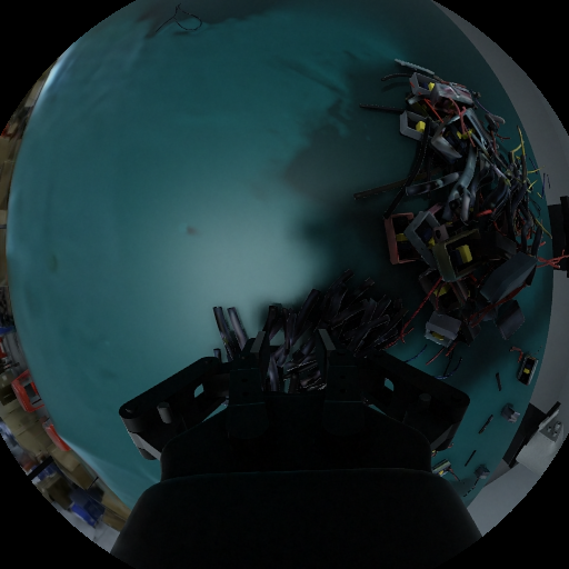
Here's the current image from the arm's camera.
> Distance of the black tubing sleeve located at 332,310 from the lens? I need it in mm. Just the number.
188
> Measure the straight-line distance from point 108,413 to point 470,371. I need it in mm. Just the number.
549
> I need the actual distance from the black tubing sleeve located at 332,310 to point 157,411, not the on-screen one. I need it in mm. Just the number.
155
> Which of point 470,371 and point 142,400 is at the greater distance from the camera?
point 470,371
